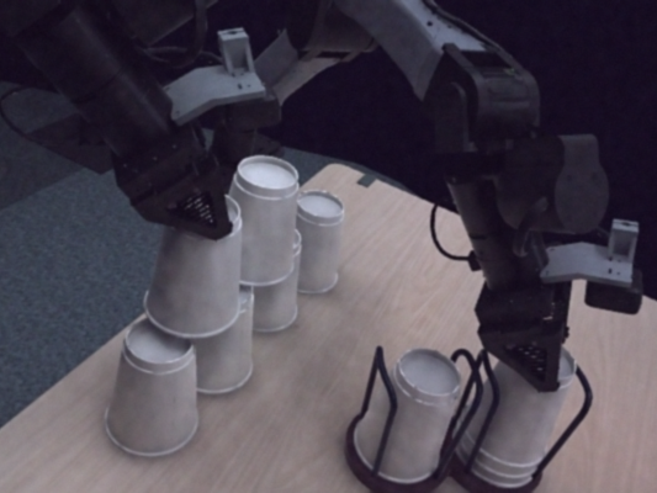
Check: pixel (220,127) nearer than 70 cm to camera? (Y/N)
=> N
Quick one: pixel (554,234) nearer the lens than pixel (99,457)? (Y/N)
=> N
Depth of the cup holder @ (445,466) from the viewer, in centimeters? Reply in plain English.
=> Close to 65.7 cm.
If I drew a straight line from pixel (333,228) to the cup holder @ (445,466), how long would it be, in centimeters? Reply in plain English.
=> Estimated: 31.0 cm.
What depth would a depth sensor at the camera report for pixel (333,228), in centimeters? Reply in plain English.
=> The camera is 83.3 cm from pixel (333,228).
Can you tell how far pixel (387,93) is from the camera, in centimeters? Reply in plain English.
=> Maybe 237.4 cm.
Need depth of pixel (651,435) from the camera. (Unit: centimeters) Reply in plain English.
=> That's 80.1 cm.
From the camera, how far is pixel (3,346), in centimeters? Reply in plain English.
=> Roughly 151.5 cm from the viewpoint.
